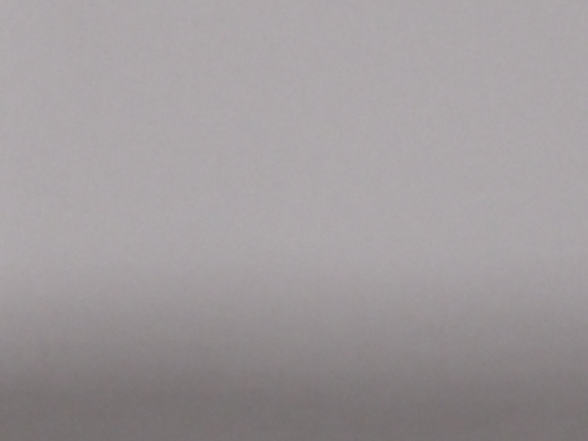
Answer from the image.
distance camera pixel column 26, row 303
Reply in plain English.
Along the camera's viewing axis, pixel column 26, row 303 is 0.073 m out.

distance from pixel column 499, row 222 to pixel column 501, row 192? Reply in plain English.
The distance of pixel column 499, row 222 from pixel column 501, row 192 is about 0.002 m.

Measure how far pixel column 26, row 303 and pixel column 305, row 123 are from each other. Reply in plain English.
The estimated distance from pixel column 305, row 123 to pixel column 26, row 303 is 0.019 m.

